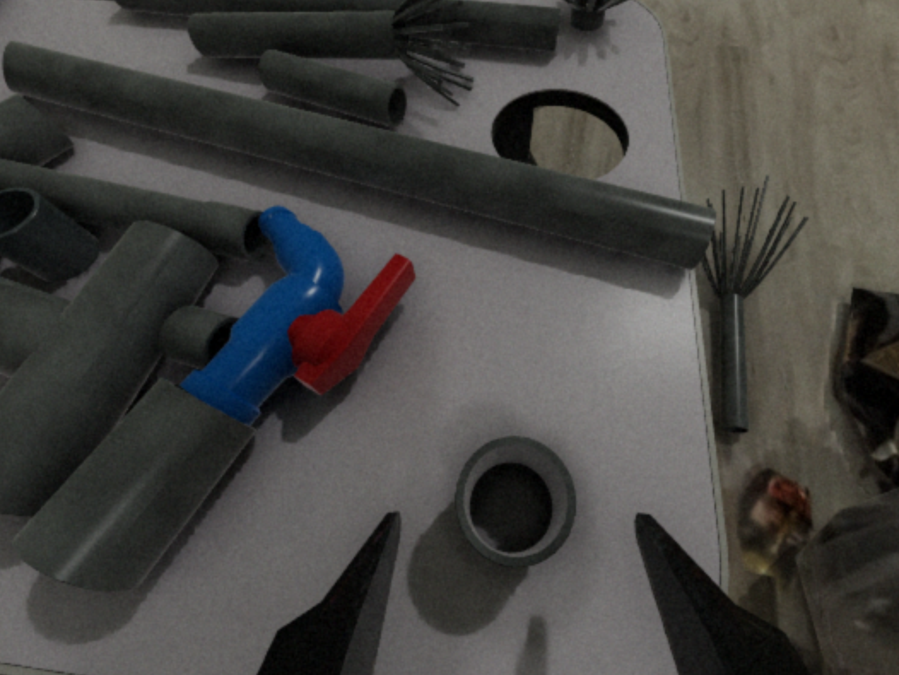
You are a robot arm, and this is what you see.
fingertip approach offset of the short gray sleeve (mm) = 12
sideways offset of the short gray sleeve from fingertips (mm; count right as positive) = 14
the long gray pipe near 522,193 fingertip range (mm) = 125
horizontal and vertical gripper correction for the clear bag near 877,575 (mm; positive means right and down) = [244, 169]
